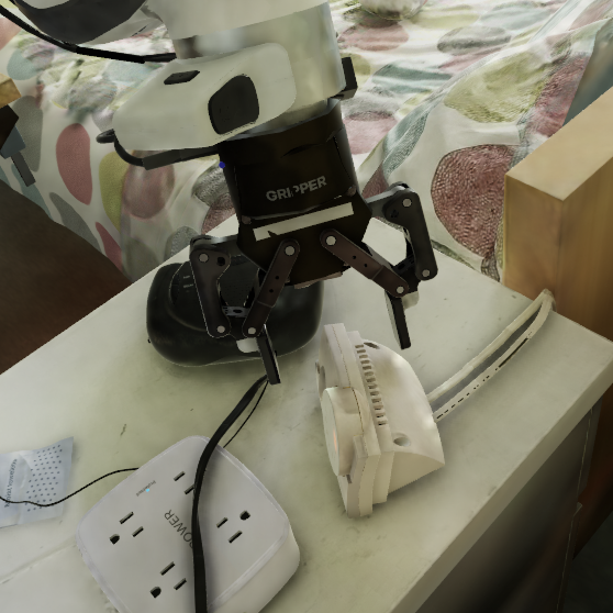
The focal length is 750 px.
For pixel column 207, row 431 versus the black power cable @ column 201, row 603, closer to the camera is the black power cable @ column 201, row 603.
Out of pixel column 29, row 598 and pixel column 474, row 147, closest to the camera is pixel column 29, row 598.
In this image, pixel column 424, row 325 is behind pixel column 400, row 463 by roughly 4.9 inches.
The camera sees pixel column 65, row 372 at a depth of 23.7 inches.
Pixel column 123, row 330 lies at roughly 24.6 inches from the camera.
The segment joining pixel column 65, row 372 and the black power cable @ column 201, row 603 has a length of 10.3 inches.
